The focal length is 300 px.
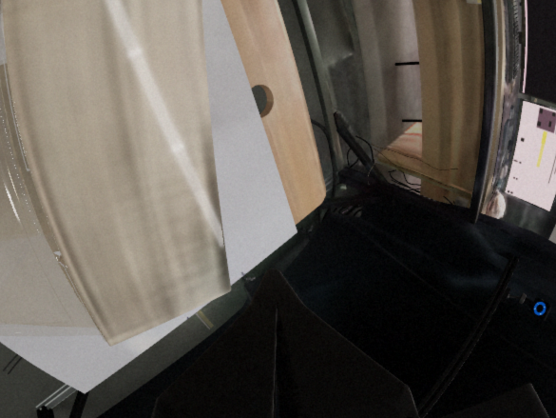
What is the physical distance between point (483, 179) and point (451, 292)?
21.35 inches

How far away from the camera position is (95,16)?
0.062 metres

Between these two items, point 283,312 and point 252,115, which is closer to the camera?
point 283,312

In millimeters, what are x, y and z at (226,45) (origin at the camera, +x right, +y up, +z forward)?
(-63, 206, 334)

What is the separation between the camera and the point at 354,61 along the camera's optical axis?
4.741ft

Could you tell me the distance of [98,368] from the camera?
376 millimetres

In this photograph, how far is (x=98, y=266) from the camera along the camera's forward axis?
0.301 feet

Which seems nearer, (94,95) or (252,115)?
(94,95)

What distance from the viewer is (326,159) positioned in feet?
5.183

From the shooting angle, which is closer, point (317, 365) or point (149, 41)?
point (317, 365)

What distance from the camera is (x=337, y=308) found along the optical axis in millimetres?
1320

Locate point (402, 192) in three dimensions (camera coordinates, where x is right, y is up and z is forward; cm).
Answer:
(60.3, 8.0, 136.4)

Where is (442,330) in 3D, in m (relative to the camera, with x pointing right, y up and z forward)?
(0.686, -0.497, 1.042)

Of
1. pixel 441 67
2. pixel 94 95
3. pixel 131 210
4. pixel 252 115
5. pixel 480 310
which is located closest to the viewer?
pixel 94 95

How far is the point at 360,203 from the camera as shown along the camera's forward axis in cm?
147.6

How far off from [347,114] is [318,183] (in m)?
1.134

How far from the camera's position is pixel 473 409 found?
34mm

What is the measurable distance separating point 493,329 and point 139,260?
4.562ft

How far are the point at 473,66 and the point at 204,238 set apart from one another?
1456 millimetres

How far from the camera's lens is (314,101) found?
1.372 meters

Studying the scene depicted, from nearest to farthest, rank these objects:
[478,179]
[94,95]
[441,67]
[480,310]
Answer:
[94,95], [478,179], [480,310], [441,67]

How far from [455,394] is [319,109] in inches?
55.15
